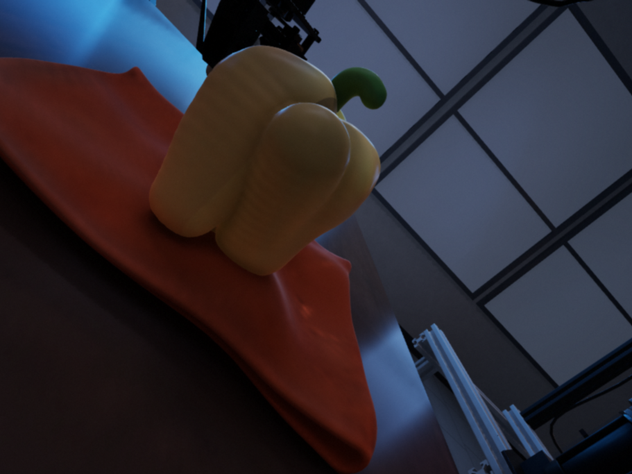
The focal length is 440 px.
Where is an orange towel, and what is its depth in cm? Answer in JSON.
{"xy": [277, 318], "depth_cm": 12.8}
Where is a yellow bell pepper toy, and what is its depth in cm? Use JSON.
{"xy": [291, 131], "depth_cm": 9.7}
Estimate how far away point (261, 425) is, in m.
0.11
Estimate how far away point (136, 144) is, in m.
0.16
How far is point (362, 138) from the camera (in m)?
0.12
